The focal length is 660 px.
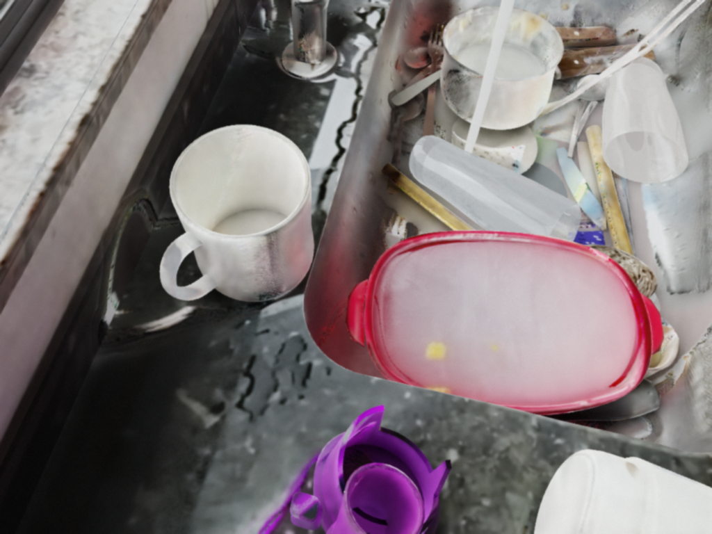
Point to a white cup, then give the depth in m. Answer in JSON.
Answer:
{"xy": [225, 197], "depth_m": 0.486}

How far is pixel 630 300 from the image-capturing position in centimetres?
53.8

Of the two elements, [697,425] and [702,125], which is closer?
[697,425]

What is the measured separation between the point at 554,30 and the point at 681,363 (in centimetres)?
36.5

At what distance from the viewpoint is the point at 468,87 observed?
678 millimetres

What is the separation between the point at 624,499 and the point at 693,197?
1.341 ft

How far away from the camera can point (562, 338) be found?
0.522m

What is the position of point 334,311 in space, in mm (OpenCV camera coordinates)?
(-19, 41, 599)

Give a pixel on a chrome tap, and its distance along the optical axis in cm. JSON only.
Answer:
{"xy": [314, 53], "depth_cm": 57.6}

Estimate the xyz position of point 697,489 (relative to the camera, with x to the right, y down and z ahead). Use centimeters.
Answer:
(18.2, 11.8, 35.2)

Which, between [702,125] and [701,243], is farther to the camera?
[702,125]

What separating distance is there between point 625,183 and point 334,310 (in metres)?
0.344

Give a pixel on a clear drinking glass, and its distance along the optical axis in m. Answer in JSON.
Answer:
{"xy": [655, 135], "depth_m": 0.727}

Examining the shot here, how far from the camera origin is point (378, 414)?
14.37 inches

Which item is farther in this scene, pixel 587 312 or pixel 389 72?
pixel 389 72

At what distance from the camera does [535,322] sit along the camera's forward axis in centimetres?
52.7

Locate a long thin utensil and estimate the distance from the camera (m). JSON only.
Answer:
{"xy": [599, 78], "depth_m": 0.730}

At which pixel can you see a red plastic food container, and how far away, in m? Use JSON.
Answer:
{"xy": [520, 349], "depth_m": 0.517}

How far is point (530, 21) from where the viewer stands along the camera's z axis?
72.2 centimetres

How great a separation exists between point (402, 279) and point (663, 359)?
0.807ft

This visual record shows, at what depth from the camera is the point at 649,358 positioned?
0.511 m

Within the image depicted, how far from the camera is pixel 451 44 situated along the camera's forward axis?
72.1 cm
